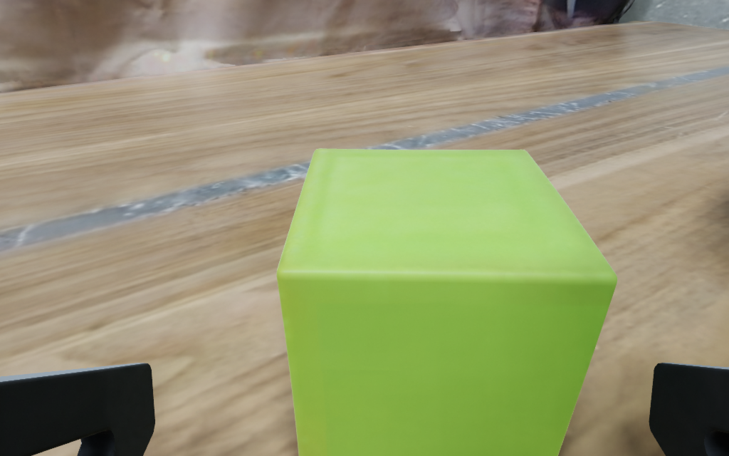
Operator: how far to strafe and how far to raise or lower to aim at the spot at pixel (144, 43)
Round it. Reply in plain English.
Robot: 21 centimetres to the left and 15 centimetres up, roughly.
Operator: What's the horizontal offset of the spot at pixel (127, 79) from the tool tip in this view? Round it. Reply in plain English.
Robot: About 22 centimetres to the left, I think.
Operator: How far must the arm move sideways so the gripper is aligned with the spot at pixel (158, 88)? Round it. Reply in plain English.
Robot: From here, 18 centimetres to the left.
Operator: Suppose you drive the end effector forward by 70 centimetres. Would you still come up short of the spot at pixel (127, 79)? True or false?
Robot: false
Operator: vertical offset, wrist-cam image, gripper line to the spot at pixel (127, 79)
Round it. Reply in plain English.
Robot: That's 12 centimetres up, gripper frame.
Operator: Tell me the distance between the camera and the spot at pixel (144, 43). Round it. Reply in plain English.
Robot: Its depth is about 42 centimetres.
